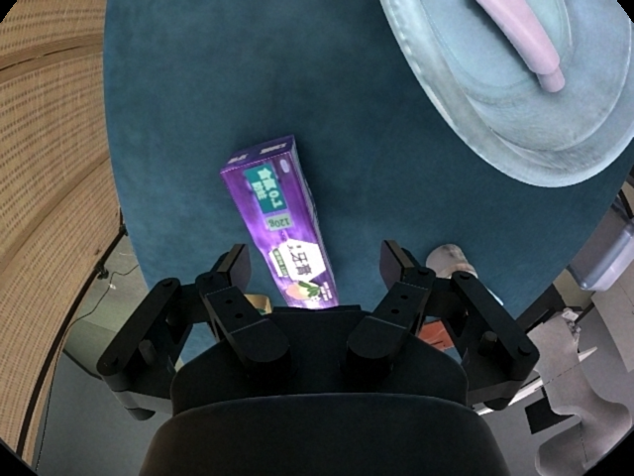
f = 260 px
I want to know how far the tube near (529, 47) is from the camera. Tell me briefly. About 0.114 m.
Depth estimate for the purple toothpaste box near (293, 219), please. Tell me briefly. It's 0.210 m away.
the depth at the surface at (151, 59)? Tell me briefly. The camera is 0.149 m from the surface at (151, 59).
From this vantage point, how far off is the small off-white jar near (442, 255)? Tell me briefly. I'd estimate 0.276 m.
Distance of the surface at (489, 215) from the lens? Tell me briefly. It's roughly 0.258 m from the lens.
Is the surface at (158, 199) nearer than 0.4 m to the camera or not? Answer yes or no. Yes.
